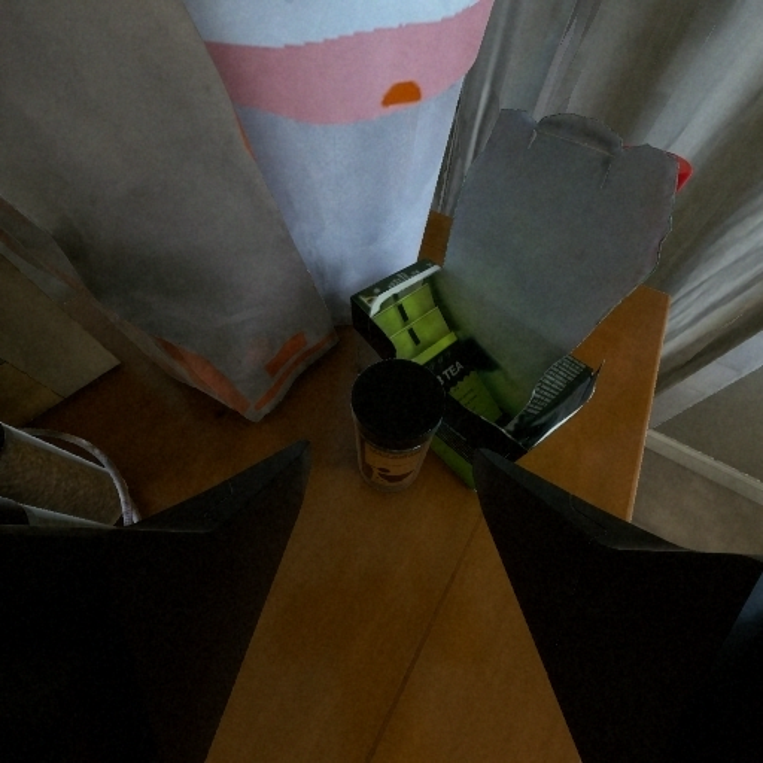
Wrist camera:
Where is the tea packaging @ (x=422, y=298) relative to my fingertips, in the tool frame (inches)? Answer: right by 1.1, up by 2.0 and forward by 5.5
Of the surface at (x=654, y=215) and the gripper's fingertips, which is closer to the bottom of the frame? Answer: the gripper's fingertips
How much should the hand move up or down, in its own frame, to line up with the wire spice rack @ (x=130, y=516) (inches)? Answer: down by 1.9
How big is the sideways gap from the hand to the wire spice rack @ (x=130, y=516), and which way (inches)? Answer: left by 5.0
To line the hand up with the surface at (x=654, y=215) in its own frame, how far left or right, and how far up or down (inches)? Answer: right by 3.7 and up by 3.3
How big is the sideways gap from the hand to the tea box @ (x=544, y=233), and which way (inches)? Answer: right by 2.9
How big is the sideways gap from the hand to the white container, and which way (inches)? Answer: right by 1.9
